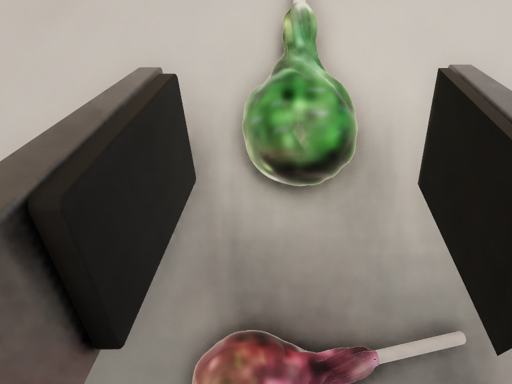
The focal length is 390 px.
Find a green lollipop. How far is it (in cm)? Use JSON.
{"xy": [291, 134], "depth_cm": 8.6}
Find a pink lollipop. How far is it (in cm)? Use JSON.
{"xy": [276, 361], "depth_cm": 9.1}
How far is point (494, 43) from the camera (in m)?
0.115
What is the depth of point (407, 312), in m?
0.112
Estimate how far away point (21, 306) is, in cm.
3.5
